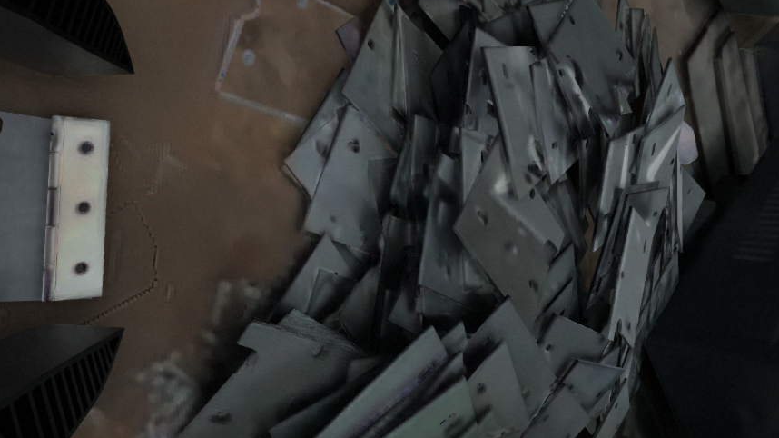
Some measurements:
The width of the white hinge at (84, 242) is 0.018 m.
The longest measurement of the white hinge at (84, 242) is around 0.058 m.
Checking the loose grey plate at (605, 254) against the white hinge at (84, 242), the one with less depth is the white hinge.
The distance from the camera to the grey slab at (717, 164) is 0.584 m.
